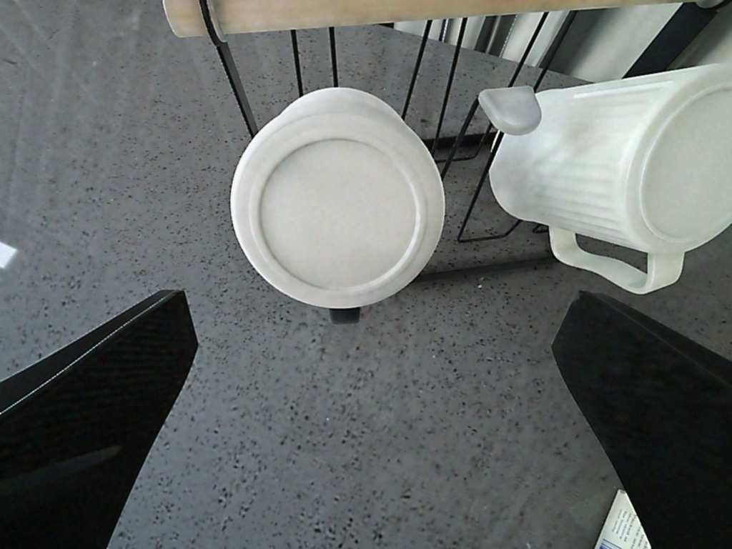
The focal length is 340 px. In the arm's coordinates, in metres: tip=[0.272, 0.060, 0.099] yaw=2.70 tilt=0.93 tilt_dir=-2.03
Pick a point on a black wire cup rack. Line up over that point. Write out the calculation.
Black wire cup rack: pixel (189, 14)
Where the gripper would land: (361, 371)
Gap right in the image: about -0.069 m
Gap up in the image: about 0.111 m
Image right, in the arm's axes = (cos(yaw), sin(yaw)) = (cos(2.70), sin(2.70)) = (-0.904, 0.427)
Image up, in the arm's axes = (-sin(yaw), cos(yaw)) = (-0.427, -0.904)
Move = gap right * image right + gap up * image up = -0.069 * (-0.904, 0.427) + 0.111 * (-0.427, -0.904) = (0.015, -0.130) m
New position = tip + move = (0.272, 0.060) + (0.015, -0.130) = (0.287, -0.070) m
Length of the move = sqrt(0.015^2 + (-0.130)^2) = 0.131 m
Lined up to begin with (within 0.02 m)? 0.131 >= 0.02, so no
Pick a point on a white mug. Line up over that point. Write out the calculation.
White mug: pixel (307, 226)
Where the gripper would land: (361, 371)
Gap right in the image: about -0.026 m
Gap up in the image: about 0.044 m
Image right, in the arm's axes = (cos(yaw), sin(yaw)) = (cos(2.70), sin(2.70)) = (-0.904, 0.427)
Image up, in the arm's axes = (-sin(yaw), cos(yaw)) = (-0.427, -0.904)
Move = gap right * image right + gap up * image up = -0.026 * (-0.904, 0.427) + 0.044 * (-0.427, -0.904) = (0.005, -0.051) m
New position = tip + move = (0.272, 0.060) + (0.005, -0.051) = (0.277, 0.009) m
Length of the move = sqrt(0.005^2 + (-0.051)^2) = 0.051 m
Lined up to begin with (within 0.02 m)? 0.051 >= 0.02, so no
